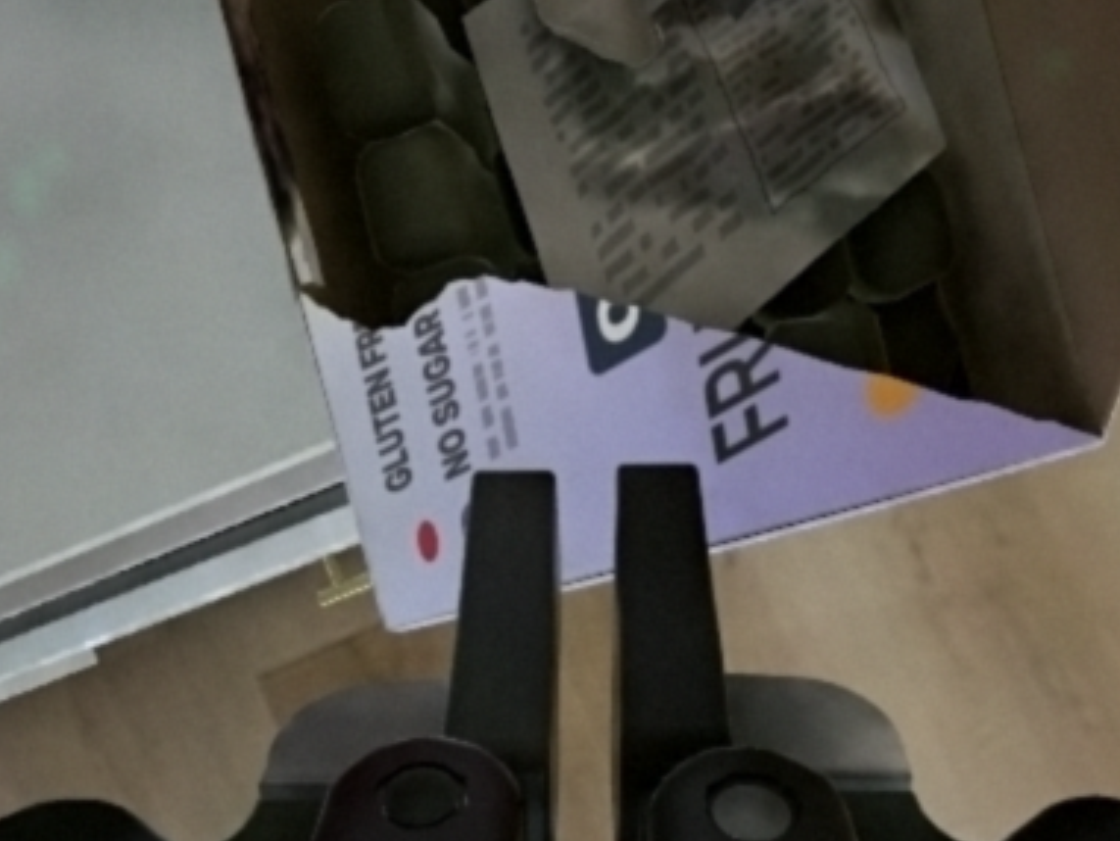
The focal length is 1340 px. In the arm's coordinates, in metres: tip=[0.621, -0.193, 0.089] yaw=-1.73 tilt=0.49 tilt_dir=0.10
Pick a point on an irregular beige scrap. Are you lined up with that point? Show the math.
Irregular beige scrap: at (583, 1)
Going straight down, the gripper lands at: (676, 481)
Gap right in the image: about -0.020 m
Gap up in the image: about 0.096 m
Image right, in the arm's axes = (cos(yaw), sin(yaw)) = (cos(-1.73), sin(-1.73)) = (-0.159, -0.987)
Image up, in the arm's axes = (-sin(yaw), cos(yaw)) = (0.987, -0.159)
Move = gap right * image right + gap up * image up = -0.020 * (-0.159, -0.987) + 0.096 * (0.987, -0.159) = (0.098, 0.004) m
Target = tip + move = (0.621, -0.193) + (0.098, 0.004) = (0.719, -0.189) m
Distance to move = sqrt(0.098^2 + 0.004^2) = 0.098 m
Lined up (within 0.02 m)? 0.098 >= 0.02, so no
